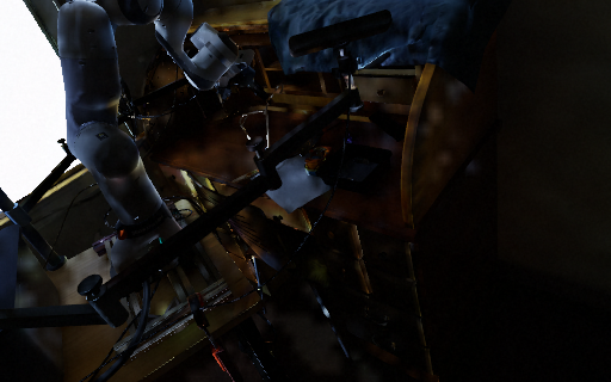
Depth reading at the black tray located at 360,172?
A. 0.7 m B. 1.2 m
B.
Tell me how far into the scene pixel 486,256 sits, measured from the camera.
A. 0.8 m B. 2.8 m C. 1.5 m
C.
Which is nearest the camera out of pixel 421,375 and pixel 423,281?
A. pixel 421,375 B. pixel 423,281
B.
